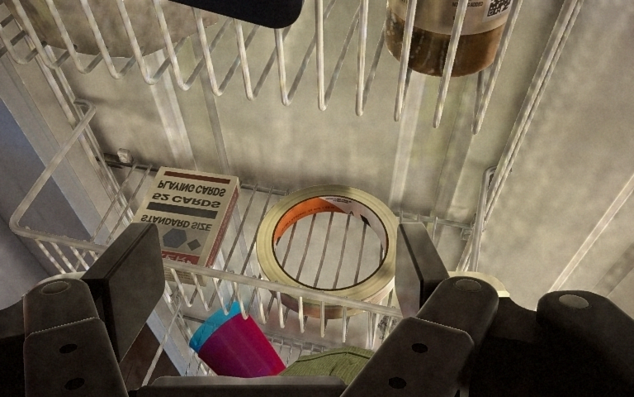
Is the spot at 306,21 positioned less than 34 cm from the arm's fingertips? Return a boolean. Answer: True
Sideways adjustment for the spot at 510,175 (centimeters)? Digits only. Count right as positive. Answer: 14.0
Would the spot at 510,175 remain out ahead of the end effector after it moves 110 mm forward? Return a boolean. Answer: True
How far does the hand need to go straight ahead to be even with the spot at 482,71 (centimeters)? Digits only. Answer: 5.1
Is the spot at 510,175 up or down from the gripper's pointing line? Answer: down
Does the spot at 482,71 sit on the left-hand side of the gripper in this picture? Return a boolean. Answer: False
